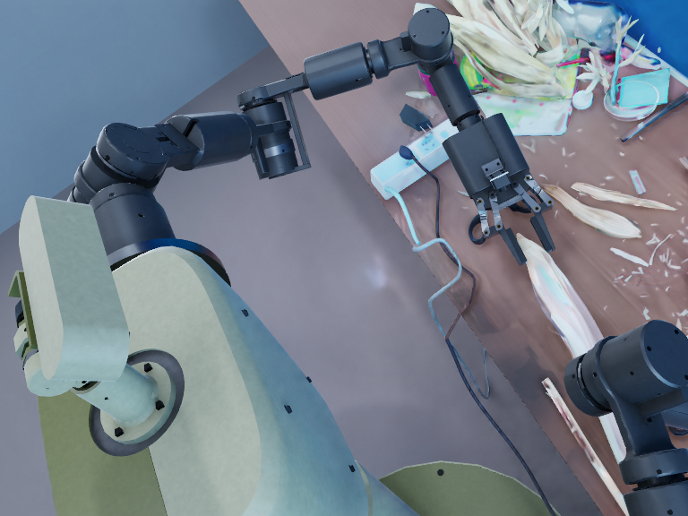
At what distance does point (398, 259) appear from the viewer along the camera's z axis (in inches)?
87.41

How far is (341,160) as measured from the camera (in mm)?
2519

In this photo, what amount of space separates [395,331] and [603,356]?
4.662 feet

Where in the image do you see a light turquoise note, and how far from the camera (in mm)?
(641, 92), 1252 mm

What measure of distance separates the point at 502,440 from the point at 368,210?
2.729 feet

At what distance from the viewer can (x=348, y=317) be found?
7.160ft

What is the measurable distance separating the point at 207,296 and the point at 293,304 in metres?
1.642

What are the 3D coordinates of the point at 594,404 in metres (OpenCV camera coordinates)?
(0.223, 0.131, 0.705)

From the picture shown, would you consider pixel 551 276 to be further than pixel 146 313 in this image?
Yes

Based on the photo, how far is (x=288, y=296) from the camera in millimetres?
2308

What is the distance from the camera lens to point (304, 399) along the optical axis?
2.288ft

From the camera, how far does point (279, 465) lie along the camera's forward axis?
54.6cm

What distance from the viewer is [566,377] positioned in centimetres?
72.2

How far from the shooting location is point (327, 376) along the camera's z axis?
210.6 cm

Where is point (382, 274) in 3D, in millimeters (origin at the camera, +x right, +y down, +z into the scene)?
(108, 47, 2214)

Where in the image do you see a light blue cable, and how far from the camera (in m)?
(416,250), 1.164 m

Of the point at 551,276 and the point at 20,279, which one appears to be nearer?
the point at 20,279

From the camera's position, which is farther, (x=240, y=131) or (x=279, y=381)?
(x=240, y=131)

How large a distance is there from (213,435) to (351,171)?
6.408ft
